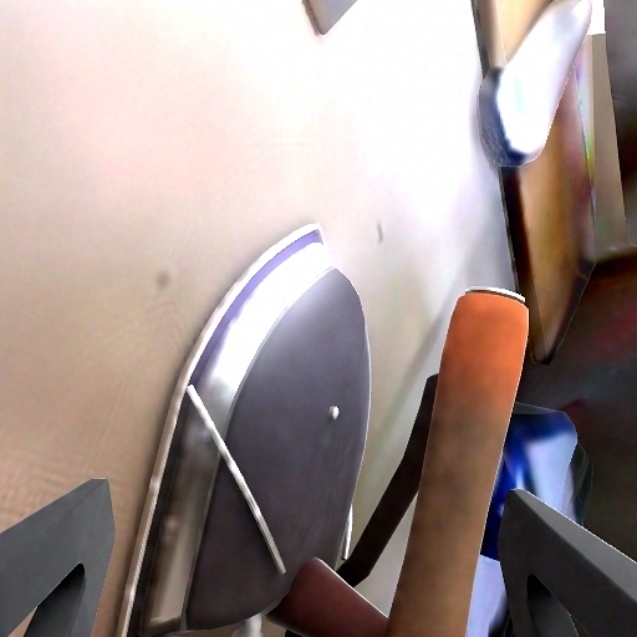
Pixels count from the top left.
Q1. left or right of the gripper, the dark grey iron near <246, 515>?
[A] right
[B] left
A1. B

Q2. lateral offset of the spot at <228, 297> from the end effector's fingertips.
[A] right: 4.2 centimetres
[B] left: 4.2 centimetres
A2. B

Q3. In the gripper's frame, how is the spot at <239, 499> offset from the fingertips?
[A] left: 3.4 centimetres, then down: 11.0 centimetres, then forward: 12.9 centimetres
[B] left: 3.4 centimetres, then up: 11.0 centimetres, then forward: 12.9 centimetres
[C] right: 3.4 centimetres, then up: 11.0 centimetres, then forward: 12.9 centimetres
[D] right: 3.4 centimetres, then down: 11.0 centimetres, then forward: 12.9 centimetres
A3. A

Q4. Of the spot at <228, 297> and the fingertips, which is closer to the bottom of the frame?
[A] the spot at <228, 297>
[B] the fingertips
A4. B

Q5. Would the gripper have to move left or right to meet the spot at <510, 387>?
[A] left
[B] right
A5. B

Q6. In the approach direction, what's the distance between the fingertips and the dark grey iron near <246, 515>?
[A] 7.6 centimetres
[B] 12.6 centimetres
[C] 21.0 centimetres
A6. B

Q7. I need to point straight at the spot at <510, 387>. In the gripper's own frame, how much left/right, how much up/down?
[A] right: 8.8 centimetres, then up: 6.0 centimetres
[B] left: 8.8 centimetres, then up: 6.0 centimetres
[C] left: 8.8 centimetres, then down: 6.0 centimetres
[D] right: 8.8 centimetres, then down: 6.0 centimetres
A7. D

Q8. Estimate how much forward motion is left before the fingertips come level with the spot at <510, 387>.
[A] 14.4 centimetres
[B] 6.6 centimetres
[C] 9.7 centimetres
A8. A

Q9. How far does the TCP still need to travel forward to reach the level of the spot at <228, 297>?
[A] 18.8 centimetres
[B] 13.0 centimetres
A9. A

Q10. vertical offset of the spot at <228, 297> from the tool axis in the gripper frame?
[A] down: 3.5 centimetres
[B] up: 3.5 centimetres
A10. A

